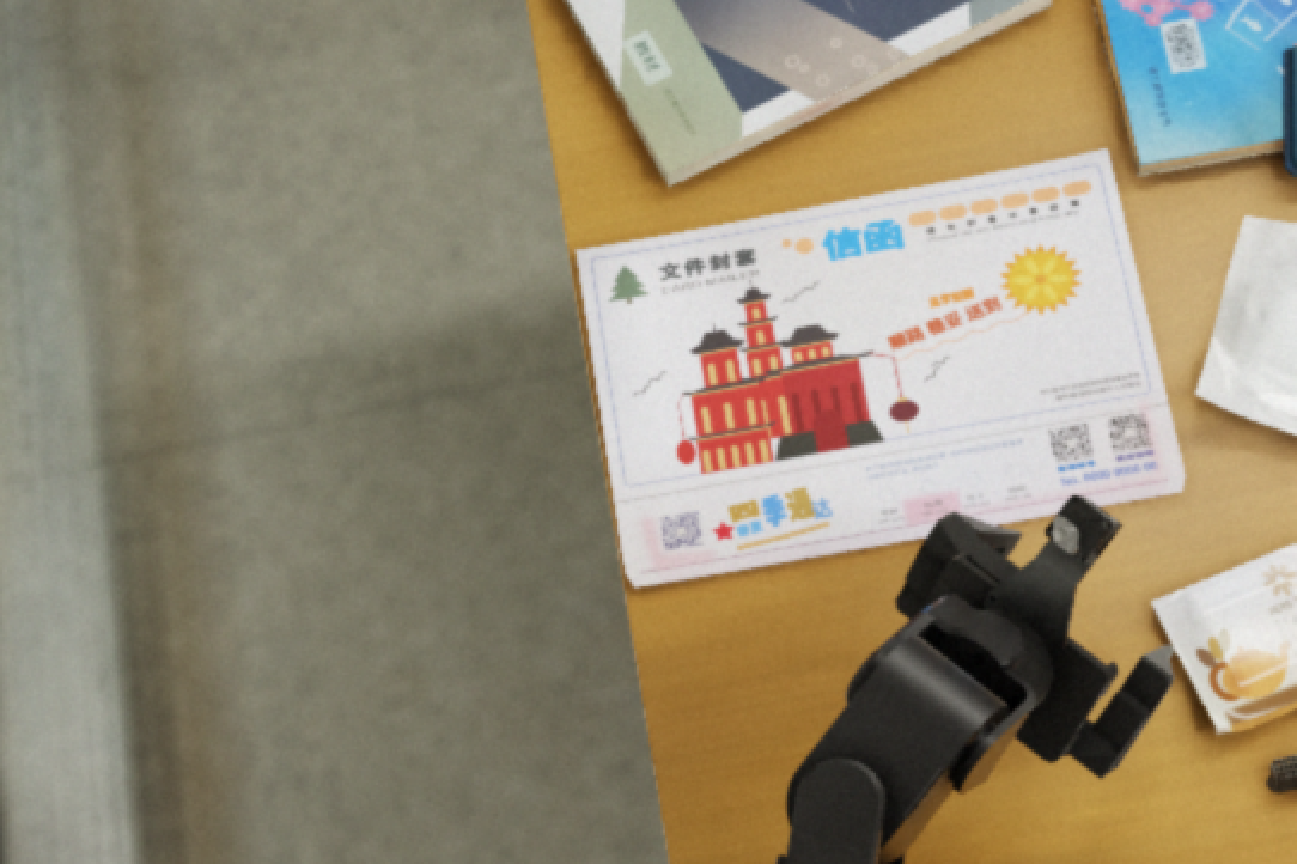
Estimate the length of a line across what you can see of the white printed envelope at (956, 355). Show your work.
True span ≈ 32.4 cm
Edge pixels: (603, 424), (1148, 319)
Apparent span = sqrt((1148 - 603)^2 + (424 - 319)^2) = 555 px
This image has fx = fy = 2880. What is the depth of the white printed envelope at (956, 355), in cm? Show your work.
Depth = focal length * true span / apparent span = 2880 * 32.4 / 555 = 168.1 cm
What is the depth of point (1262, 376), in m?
1.640
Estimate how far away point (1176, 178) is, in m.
1.713
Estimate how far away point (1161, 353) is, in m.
1.669
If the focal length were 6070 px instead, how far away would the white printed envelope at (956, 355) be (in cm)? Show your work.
Depth = focal length * true span / apparent span = 6070 * 32.4 / 555 = 354.4 cm
